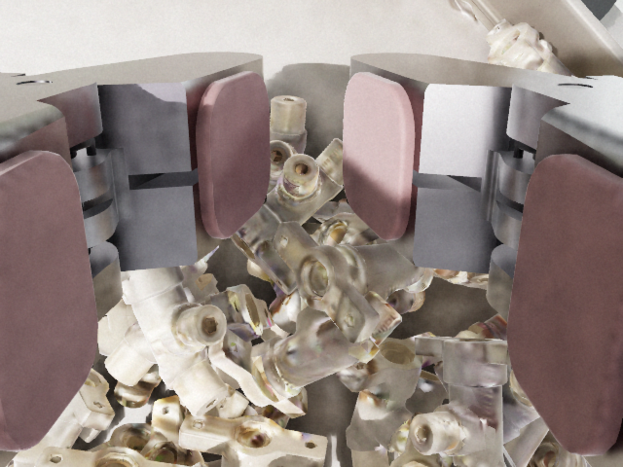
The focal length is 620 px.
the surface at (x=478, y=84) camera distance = 4 in.
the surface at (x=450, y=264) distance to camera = 4 in.
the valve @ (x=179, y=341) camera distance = 6 in.
